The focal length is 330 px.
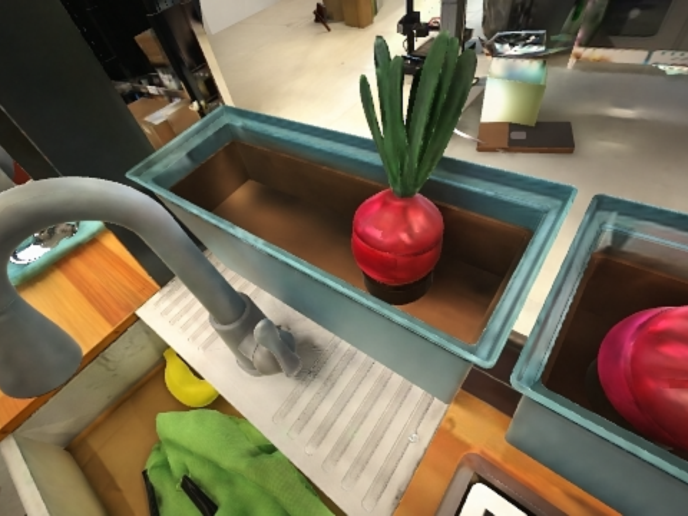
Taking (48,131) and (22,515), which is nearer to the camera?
(48,131)

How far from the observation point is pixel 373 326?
172 mm

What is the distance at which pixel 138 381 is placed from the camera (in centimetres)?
40.7

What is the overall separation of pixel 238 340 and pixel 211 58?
1.51 metres

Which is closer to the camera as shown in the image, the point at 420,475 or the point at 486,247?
the point at 486,247

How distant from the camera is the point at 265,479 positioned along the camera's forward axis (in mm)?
275

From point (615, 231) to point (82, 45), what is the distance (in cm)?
36.8

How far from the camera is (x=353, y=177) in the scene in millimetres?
222

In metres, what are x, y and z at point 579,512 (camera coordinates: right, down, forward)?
(0.144, 0.156, 0.209)

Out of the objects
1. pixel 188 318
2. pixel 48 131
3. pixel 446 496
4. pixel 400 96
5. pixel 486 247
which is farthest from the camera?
pixel 188 318

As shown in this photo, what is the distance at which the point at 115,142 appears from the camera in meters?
0.29

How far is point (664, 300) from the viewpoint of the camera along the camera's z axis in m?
0.15

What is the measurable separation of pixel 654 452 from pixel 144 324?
0.43 m

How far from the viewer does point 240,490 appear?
305 mm

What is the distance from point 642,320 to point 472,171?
9.5 cm

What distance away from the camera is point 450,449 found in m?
0.24

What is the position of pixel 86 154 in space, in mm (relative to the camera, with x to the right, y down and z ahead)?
(-220, -89, 279)
